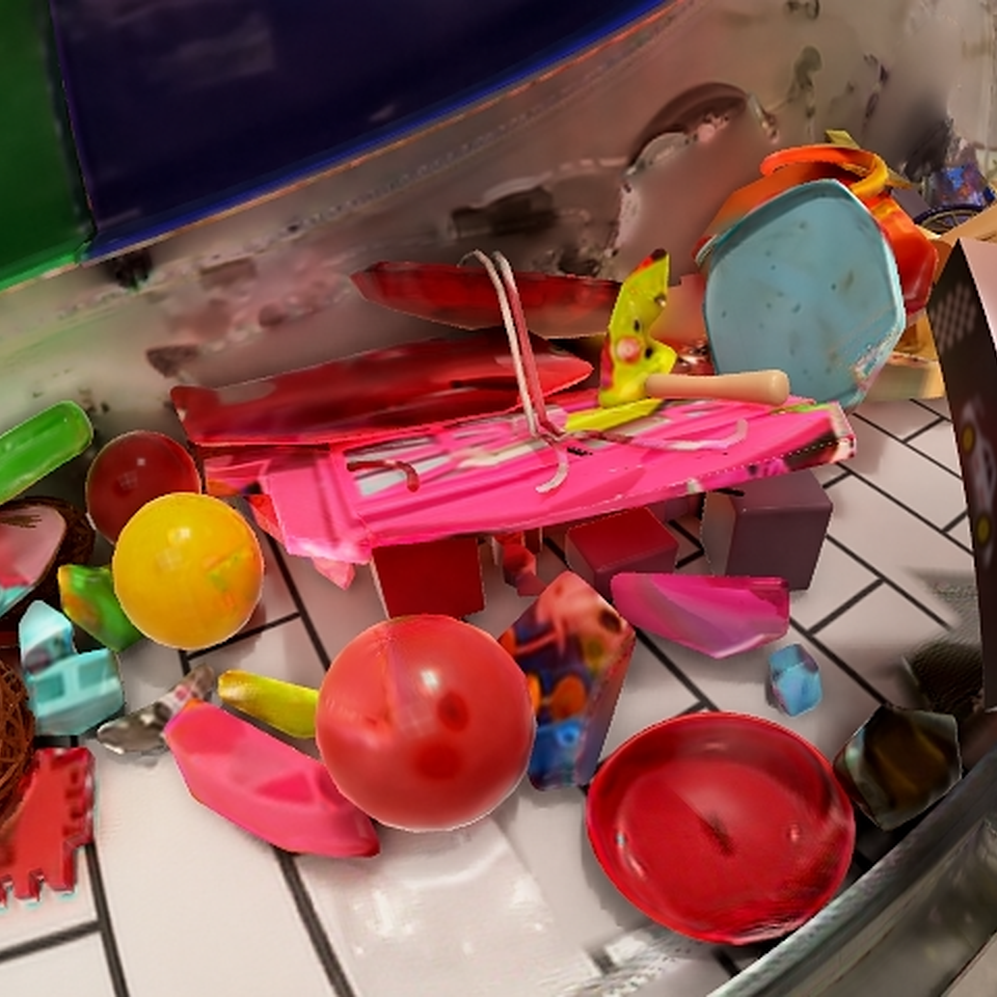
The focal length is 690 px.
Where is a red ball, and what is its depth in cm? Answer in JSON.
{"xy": [451, 715], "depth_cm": 17.1}
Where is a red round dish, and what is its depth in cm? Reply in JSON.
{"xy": [725, 796], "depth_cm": 20.3}
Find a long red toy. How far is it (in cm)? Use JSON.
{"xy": [252, 410], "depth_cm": 31.7}
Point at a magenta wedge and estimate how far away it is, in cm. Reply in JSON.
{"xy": [682, 609], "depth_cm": 23.9}
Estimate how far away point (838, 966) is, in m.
0.139
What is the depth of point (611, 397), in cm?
29.9
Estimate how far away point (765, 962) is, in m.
0.135
